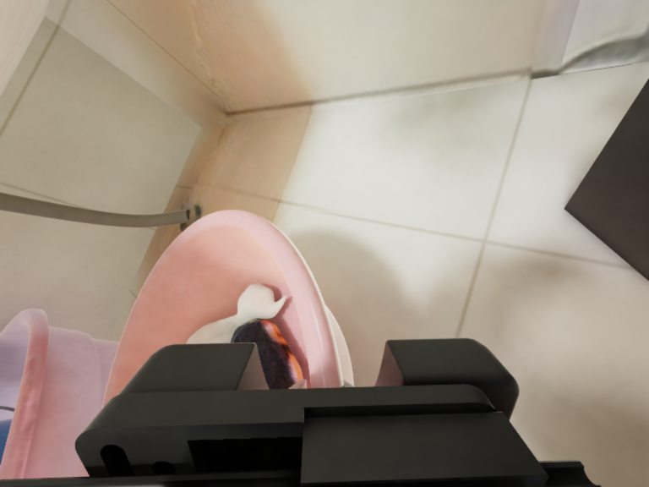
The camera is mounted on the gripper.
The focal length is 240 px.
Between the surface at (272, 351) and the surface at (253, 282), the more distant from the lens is the surface at (253, 282).
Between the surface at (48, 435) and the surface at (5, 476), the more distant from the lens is the surface at (48, 435).
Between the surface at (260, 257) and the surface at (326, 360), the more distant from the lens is the surface at (260, 257).
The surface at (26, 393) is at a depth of 26.4 centimetres.
